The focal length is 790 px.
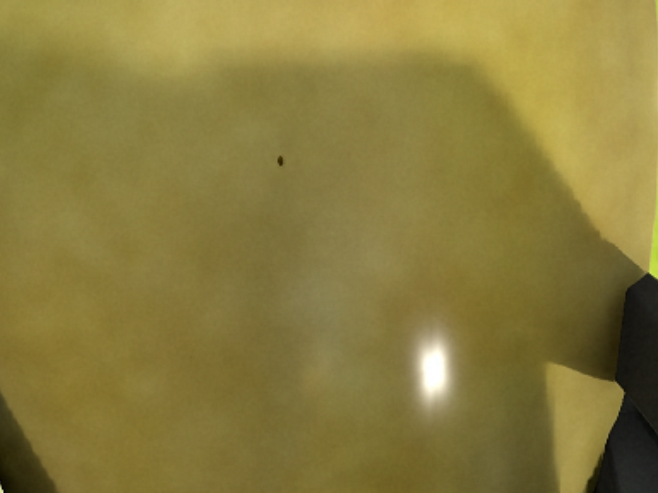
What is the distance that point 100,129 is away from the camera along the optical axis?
64 mm

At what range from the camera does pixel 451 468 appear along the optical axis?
0.072 metres

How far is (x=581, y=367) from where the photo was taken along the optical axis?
7.6 cm

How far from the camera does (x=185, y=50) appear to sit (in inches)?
2.43

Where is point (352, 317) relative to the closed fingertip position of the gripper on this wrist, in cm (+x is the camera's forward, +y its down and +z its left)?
(-2.6, 0.2, -0.7)

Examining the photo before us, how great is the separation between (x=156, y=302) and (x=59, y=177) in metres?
0.013

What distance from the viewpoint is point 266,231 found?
64 millimetres

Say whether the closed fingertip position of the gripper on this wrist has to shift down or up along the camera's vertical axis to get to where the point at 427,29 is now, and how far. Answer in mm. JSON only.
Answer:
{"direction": "up", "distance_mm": 21}

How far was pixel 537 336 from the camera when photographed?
7.2cm

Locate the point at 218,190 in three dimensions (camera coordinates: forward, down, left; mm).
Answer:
(63, -4, 9)

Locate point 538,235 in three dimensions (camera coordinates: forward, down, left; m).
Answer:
(0.070, -0.001, -0.018)

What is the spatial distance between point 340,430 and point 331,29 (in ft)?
0.110

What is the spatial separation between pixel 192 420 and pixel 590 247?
39 mm

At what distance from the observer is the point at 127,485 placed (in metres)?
0.072

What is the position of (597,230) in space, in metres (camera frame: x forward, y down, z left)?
(0.073, -0.001, -0.024)

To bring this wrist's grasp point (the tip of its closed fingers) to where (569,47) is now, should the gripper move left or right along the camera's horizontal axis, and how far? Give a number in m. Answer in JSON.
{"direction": "right", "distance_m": 0.025}

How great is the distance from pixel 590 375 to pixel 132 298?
4.4 cm

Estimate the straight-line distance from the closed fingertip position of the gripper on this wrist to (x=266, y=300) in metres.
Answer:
0.027

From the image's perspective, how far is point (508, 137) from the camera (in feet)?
0.219

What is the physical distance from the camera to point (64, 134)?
6.5 cm
